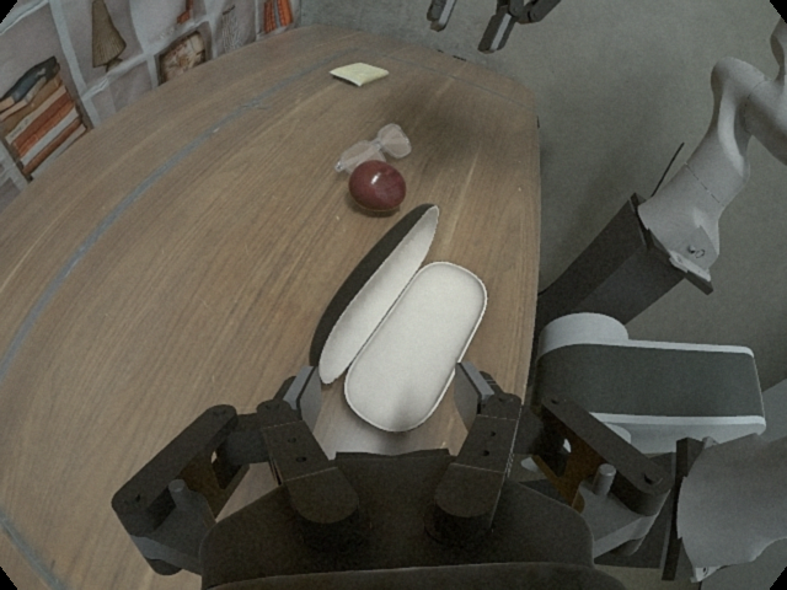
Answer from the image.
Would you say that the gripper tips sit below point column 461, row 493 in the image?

nope

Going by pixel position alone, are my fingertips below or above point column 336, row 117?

below

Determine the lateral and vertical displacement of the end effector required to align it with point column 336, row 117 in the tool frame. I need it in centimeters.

left: 7.0 centimeters and up: 25.6 centimeters

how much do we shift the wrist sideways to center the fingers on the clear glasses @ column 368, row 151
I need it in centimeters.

left: 1.7 centimeters

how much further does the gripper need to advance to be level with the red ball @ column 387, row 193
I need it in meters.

0.182 meters

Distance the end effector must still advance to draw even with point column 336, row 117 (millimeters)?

344 millimeters

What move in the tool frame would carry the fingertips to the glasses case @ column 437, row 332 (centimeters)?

right: 4.4 centimeters, down: 1.1 centimeters and forward: 12.3 centimeters

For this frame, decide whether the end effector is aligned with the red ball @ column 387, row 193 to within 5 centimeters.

nope

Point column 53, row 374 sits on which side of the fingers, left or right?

left

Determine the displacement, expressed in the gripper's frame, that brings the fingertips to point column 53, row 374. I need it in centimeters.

left: 29.6 centimeters, down: 3.1 centimeters and forward: 2.9 centimeters

